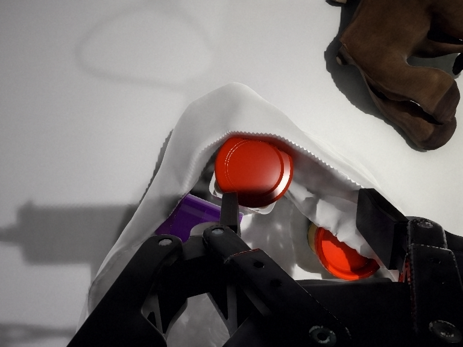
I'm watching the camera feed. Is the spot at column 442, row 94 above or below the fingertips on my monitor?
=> above
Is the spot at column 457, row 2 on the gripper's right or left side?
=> right
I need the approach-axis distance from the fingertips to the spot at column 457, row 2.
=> about 0.104 m
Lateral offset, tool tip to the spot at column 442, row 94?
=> 0.123 m to the right
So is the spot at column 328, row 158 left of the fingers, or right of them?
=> right
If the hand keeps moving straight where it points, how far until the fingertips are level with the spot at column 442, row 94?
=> about 0.096 m
